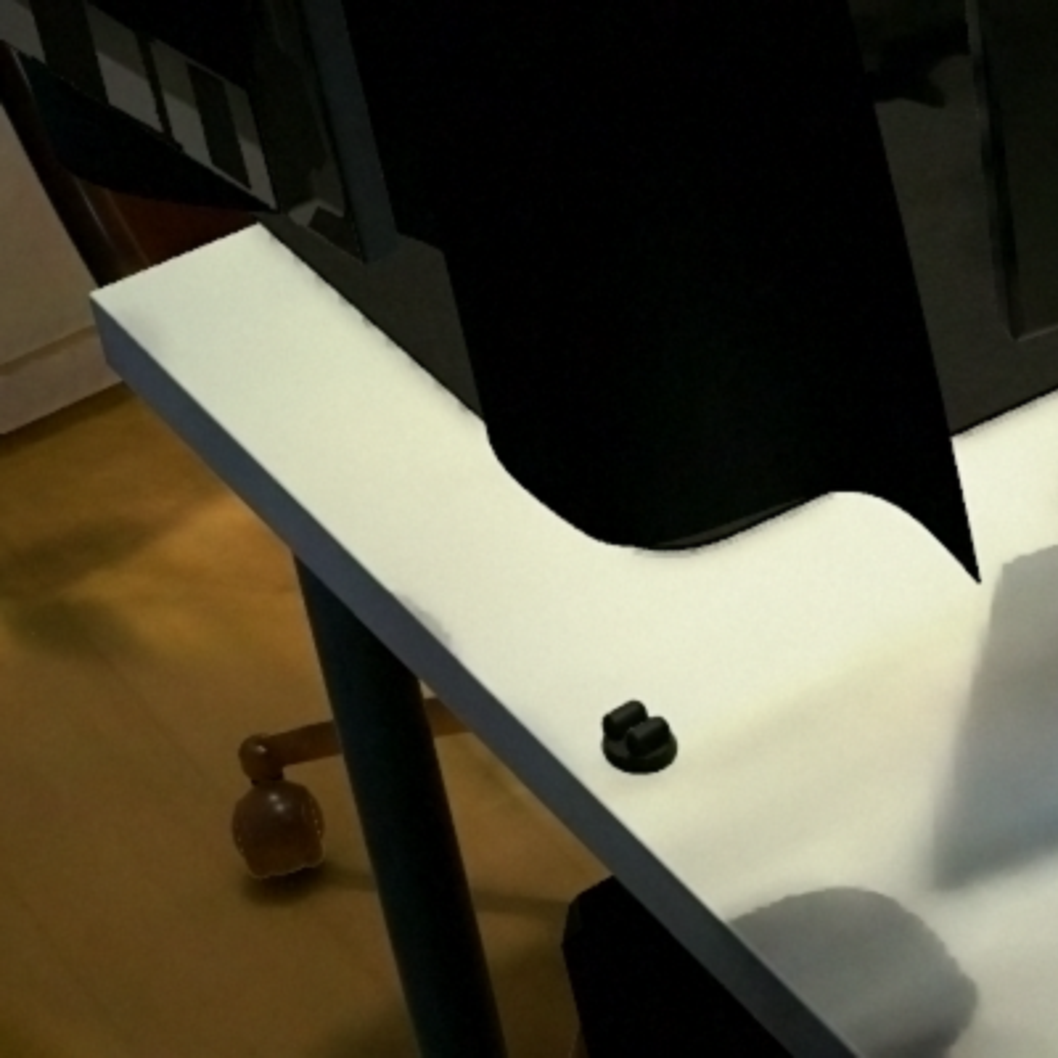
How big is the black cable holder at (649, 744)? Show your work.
Physical size ≈ 2.7 cm
Opposite edges: (603, 737), (674, 737)
Size in pixels = 674 - 603 = 71 px
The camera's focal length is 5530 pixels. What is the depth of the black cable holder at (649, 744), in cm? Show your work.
Distance from the camera = focal length * physical size / size in pixels = 5530 * 2.7 / 71 = 210.3 cm
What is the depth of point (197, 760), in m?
3.386
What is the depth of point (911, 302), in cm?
177.9
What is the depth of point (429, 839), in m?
2.459
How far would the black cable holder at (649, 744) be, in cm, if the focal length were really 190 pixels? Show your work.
Distance from the camera = focal length * physical size / size in pixels = 190 * 2.7 / 71 = 7.2 cm
